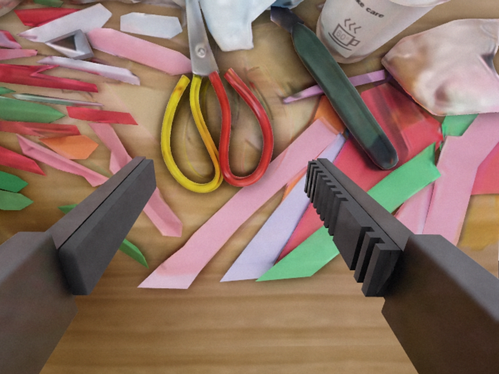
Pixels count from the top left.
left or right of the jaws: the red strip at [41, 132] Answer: left
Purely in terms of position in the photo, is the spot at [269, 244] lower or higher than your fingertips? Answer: lower
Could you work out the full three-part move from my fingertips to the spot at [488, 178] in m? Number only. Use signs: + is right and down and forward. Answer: (0.246, 0.060, 0.142)
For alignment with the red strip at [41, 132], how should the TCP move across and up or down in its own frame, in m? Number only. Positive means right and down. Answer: (-0.180, 0.020)
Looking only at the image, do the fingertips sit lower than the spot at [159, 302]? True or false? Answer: false
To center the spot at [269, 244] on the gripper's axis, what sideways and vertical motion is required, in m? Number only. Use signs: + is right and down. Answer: (0.036, 0.116)
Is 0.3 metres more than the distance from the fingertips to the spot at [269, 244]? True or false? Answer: true
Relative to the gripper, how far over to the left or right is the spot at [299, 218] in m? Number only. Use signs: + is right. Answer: 0.064
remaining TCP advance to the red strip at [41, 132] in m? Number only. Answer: 0.160
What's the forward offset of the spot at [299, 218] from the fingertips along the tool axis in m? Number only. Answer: 0.125
